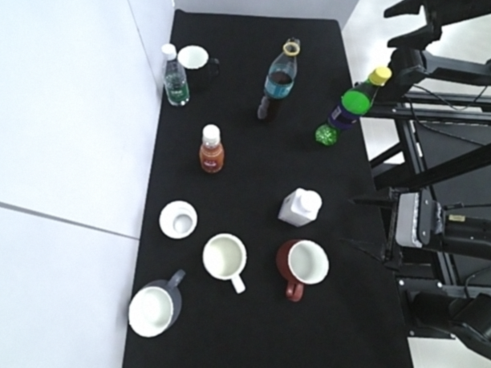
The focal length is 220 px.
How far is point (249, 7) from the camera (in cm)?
82.4
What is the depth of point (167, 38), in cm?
73.1
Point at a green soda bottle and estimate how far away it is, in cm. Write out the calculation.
Pixel: (345, 108)
Opposite edges: (316, 141), (389, 69)
Size in the image = sqrt((389 - 316)^2 + (141 - 69)^2) = 103 px
True size ≈ 22.9 cm
Depth = focal length * true size / size in the image = 220 * 22.9 / 103 = 48.9 cm
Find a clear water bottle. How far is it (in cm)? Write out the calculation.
Pixel: (173, 85)
Opposite edges: (167, 44), (180, 106)
Size in the image = sqrt((180 - 167)^2 + (106 - 44)^2) = 63 px
True size ≈ 16.9 cm
Depth = focal length * true size / size in the image = 220 * 16.9 / 63 = 59.0 cm
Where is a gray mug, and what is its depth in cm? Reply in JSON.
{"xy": [149, 301], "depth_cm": 48.2}
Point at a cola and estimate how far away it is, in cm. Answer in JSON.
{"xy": [282, 64], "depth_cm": 46.8}
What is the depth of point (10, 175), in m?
0.193
